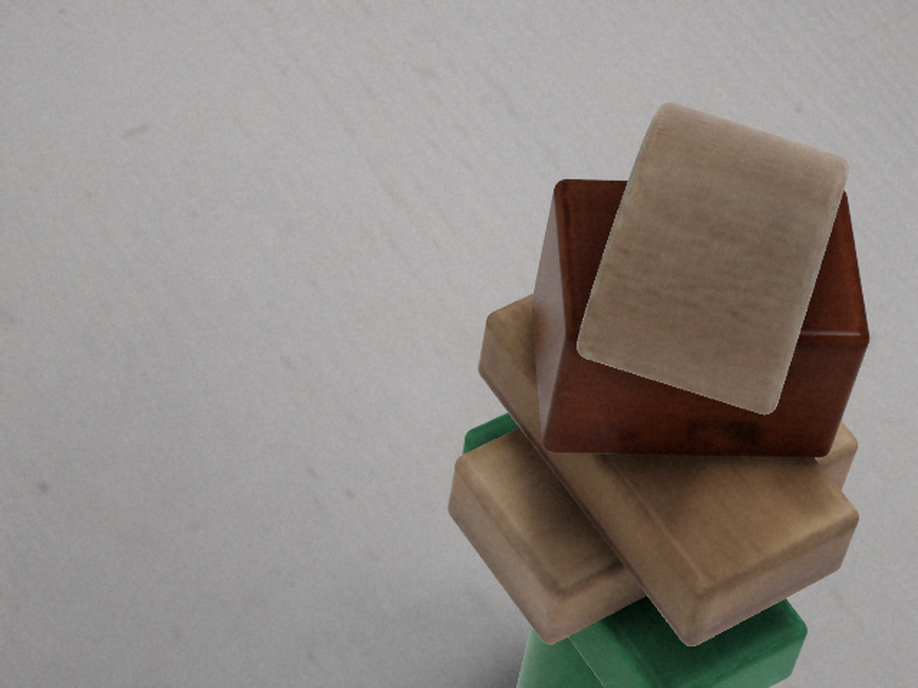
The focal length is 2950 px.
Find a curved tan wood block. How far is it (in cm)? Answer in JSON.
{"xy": [706, 214], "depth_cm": 41.4}
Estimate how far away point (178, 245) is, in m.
0.611
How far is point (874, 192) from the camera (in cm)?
63.9
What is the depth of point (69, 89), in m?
0.633
